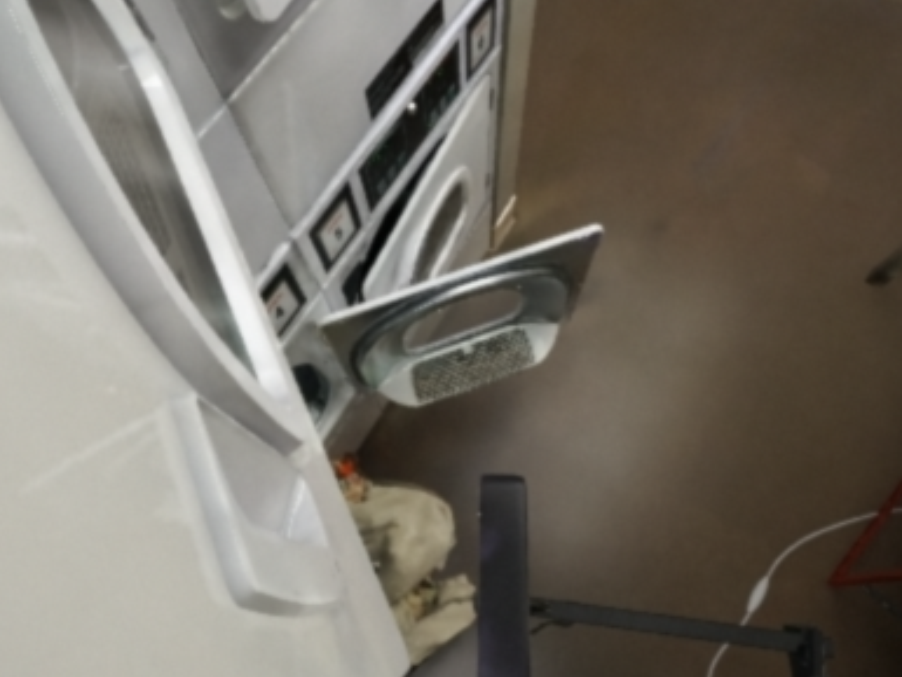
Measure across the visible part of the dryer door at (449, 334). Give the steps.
Physical span ≈ 58.4 cm
Edges: (344, 371), (582, 289)
Apparent span = √((582 − 344)² + (371 − 289)²) = 252 px
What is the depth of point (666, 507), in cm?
186.3
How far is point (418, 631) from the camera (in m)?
1.550
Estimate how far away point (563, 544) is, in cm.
184.2
